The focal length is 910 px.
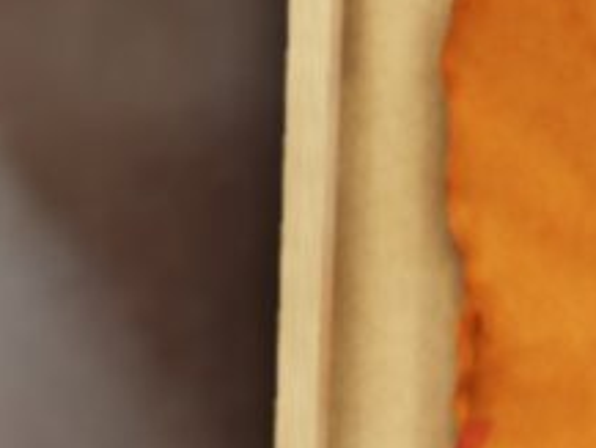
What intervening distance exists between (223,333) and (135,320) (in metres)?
0.020

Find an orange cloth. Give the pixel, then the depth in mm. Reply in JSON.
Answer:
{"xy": [589, 130], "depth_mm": 174}

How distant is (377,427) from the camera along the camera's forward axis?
0.681 feet

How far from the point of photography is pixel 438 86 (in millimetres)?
192

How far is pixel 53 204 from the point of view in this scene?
8.68 inches

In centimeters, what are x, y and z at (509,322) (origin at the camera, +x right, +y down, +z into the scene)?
(4.4, 2.1, 18.7)

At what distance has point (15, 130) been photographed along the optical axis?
219 mm

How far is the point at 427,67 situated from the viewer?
191 mm

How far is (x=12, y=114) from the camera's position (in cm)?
21.8

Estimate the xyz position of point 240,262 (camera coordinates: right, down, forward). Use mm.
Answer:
(-12, 8, 215)

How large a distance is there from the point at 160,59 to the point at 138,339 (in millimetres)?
64

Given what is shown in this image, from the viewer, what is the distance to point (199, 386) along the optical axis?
22.2 centimetres

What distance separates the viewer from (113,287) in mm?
221

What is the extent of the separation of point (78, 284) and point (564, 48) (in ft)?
0.402
